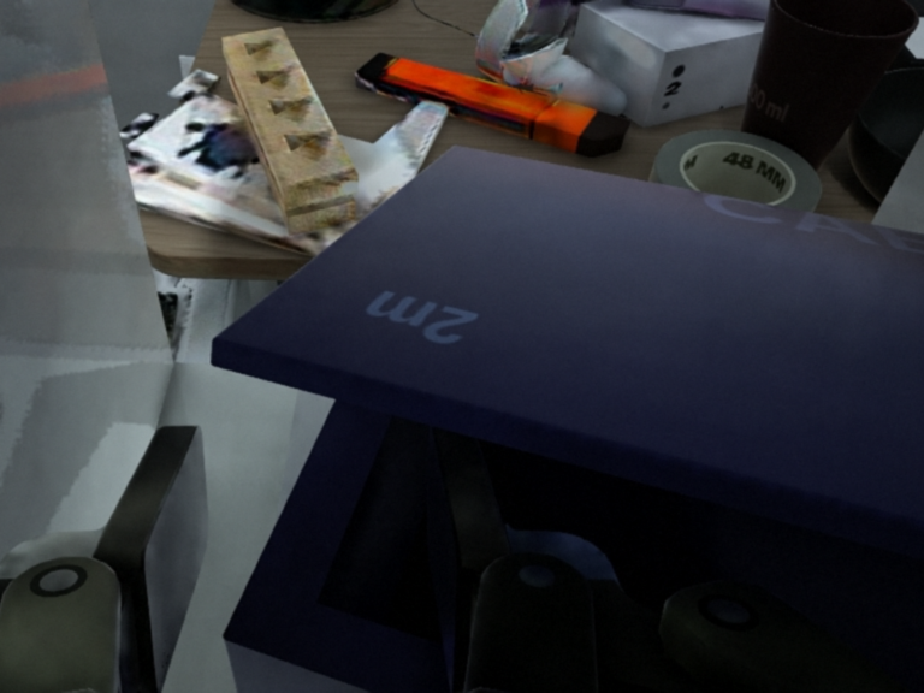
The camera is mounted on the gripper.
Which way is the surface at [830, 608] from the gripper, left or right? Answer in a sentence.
Compared with the jaws, the surface at [830, 608] is off to the right.
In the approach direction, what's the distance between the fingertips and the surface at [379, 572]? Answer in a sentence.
To be level with the surface at [379, 572], the gripper must still advance 3.8cm.
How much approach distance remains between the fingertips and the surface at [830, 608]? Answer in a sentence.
Along the tool axis, the surface at [830, 608] sits beyond the tool tip by 6.9cm.
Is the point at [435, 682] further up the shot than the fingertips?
No.
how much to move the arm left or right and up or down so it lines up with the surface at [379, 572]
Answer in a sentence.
Getting the TCP in line with the surface at [379, 572] takes 1.2cm to the right and 4.6cm down.
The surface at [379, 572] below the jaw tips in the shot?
Yes.
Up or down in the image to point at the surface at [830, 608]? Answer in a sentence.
As shown by the wrist cam, the gripper reaches the surface at [830, 608] in aim by moving down.
